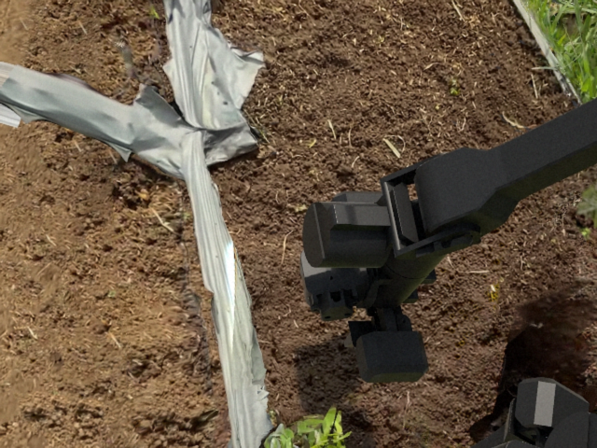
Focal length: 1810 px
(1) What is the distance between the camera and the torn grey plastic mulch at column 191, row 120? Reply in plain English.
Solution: The camera depth at the torn grey plastic mulch at column 191, row 120 is 1.92 m.
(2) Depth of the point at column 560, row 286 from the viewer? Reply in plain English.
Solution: The image puts the point at column 560, row 286 at a depth of 1.86 m.
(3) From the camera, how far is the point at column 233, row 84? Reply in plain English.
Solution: The depth of the point at column 233, row 84 is 1.95 m.
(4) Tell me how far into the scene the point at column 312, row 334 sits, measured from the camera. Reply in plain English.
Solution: In this image, the depth of the point at column 312, row 334 is roughly 1.84 m.
